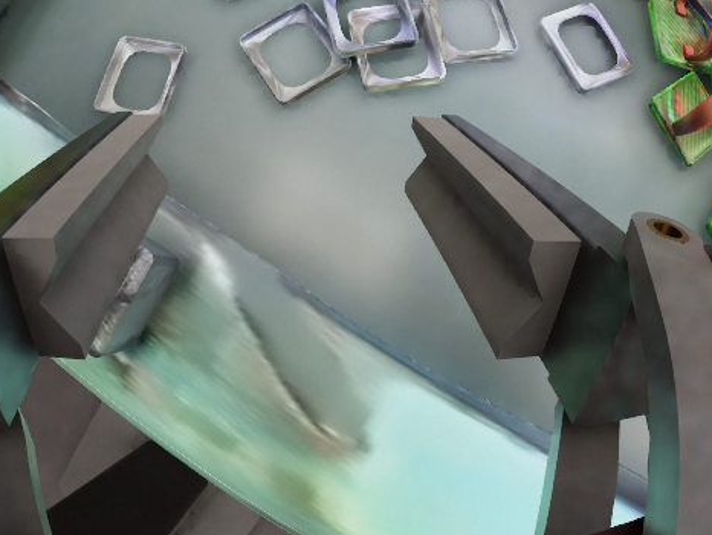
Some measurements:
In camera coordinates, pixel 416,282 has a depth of 21.9 cm.
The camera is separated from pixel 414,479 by 21.2 cm.
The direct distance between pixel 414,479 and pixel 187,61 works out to 23.5 cm.
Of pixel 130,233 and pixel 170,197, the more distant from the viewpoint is pixel 170,197.
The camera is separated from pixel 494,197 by 6.8 cm.
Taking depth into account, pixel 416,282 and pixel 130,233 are 15.4 cm apart.
